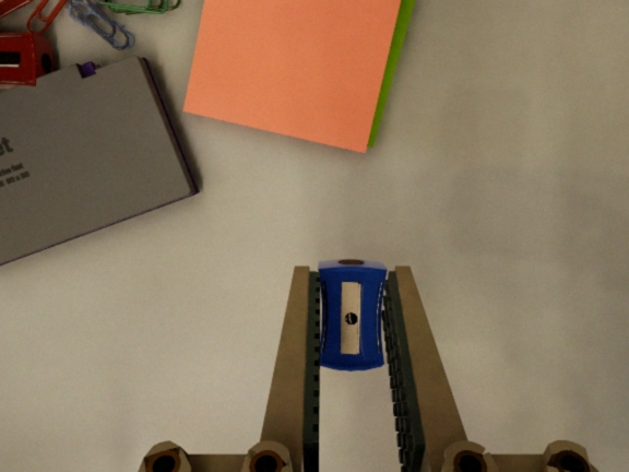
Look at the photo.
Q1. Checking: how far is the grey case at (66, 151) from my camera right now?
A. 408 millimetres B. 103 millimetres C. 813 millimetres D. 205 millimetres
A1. D

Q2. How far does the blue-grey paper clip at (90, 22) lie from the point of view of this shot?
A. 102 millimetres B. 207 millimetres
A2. B

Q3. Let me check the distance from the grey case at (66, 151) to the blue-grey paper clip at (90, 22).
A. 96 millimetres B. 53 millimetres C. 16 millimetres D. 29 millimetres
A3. B

